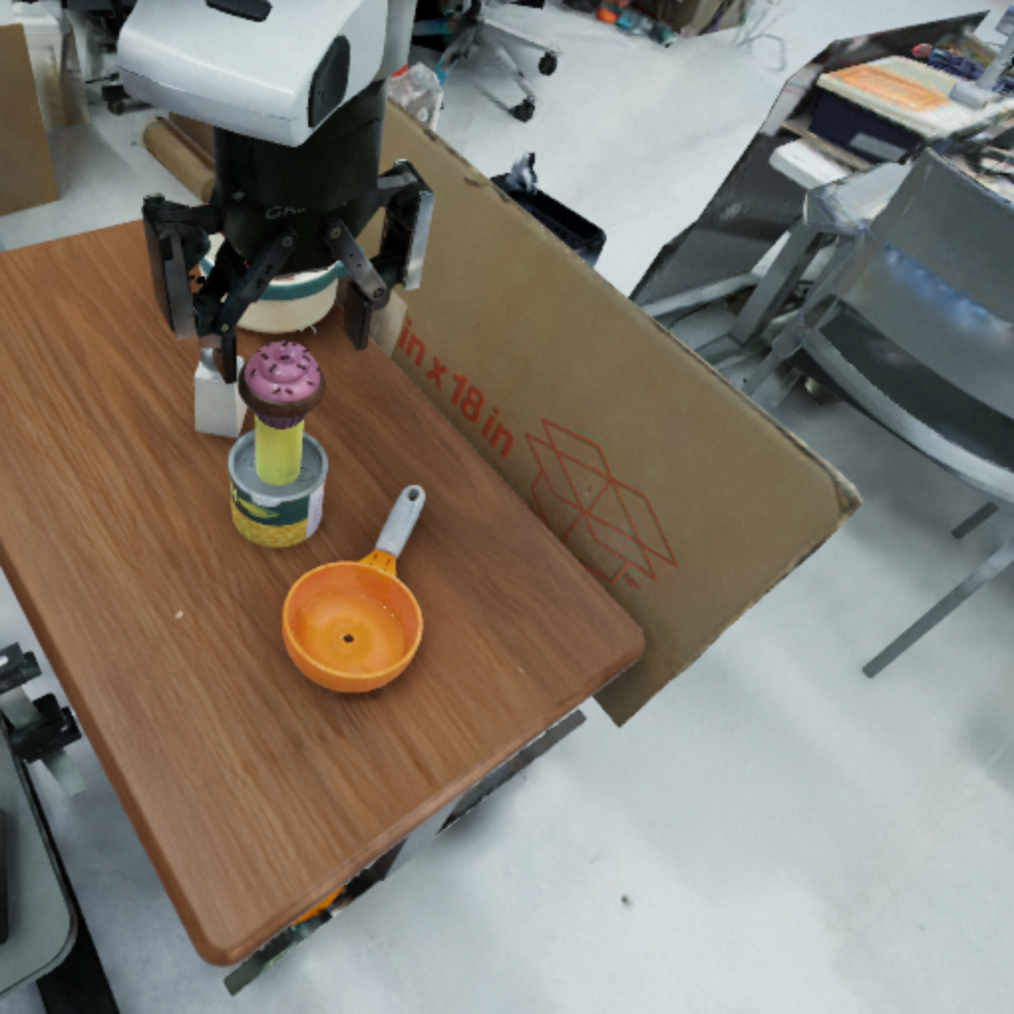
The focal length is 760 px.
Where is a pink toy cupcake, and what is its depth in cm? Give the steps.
Position in the image: (267, 374)
Edge pixels: (252, 354), (310, 411)
Size in the image = sqrt((310 - 252)^2 + (411 - 354)^2) = 81 px
True size ≈ 4.6 cm
Distance from the camera = focal length * true size / size in the image = 760 * 4.6 / 81 = 43.2 cm
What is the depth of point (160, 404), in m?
0.602
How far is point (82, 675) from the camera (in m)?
0.464
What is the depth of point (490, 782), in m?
1.159
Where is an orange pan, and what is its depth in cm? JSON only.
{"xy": [362, 635], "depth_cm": 50.6}
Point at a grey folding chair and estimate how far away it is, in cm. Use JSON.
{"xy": [957, 376], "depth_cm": 110.9}
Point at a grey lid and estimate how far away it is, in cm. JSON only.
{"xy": [307, 476], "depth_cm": 52.2}
